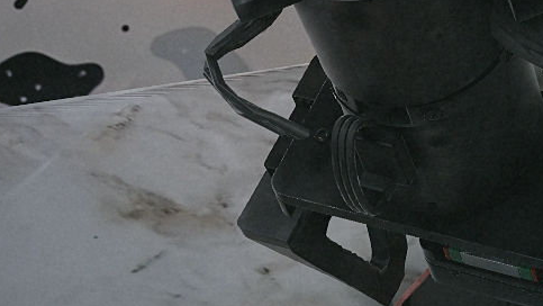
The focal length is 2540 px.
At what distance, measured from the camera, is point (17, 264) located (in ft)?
2.98

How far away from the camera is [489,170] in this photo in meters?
0.74

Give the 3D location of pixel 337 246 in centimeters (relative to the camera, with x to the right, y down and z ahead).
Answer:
(2.1, 3.0, 82.3)

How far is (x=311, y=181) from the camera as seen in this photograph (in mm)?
774

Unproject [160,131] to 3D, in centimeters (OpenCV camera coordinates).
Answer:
(-4.3, -0.8, 98.3)

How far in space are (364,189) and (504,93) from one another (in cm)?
4.9

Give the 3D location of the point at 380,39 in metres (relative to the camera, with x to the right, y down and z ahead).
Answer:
(0.029, -0.030, 0.685)

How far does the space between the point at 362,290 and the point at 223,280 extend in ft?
0.22

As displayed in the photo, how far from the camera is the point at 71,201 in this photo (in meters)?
0.94

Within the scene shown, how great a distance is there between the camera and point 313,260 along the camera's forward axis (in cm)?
81.1

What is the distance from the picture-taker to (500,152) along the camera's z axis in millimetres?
734

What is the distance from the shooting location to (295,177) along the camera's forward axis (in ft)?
2.55

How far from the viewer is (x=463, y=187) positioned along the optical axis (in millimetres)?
739

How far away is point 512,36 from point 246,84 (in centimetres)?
31.8

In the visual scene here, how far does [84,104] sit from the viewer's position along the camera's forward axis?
3.300ft

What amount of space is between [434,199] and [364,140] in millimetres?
37

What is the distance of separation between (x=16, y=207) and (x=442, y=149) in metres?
0.26
